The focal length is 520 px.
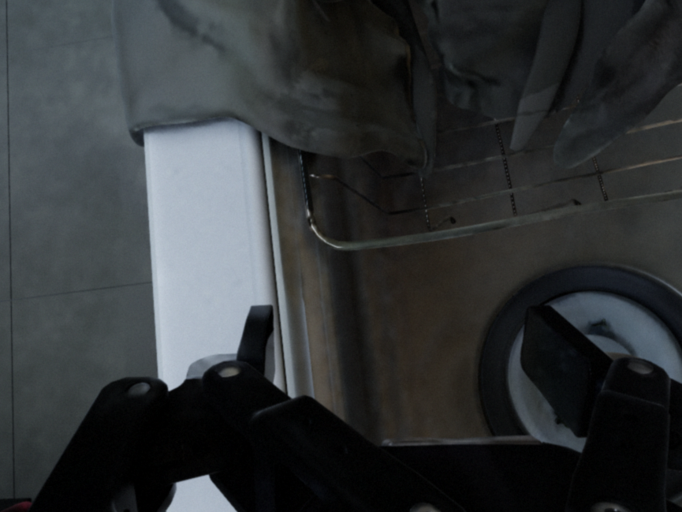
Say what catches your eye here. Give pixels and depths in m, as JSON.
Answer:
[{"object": "wire dish rack", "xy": [487, 227], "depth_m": 0.245}, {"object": "grey cloth", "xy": [337, 83], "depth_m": 0.273}]

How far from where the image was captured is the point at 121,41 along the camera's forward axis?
250 millimetres

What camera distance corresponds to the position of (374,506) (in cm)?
7.4

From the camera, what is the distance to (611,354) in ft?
0.455

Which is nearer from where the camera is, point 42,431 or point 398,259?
point 398,259

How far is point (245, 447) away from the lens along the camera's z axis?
0.116 m

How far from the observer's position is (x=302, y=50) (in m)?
0.251

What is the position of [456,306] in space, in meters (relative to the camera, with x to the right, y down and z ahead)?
(0.094, 0.041, 0.425)

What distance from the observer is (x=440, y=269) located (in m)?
0.428

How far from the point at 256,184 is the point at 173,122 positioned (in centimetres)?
5.0

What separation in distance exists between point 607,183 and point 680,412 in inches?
14.19

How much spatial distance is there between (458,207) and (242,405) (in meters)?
0.361

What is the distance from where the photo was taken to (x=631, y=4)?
1.193 feet

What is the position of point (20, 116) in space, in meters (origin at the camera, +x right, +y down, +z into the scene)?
(-0.762, -0.331, 1.190)

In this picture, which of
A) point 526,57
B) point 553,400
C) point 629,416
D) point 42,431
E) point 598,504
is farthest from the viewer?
point 42,431

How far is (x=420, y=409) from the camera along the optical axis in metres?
0.410

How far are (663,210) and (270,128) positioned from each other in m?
0.349

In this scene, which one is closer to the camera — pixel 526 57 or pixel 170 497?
pixel 170 497
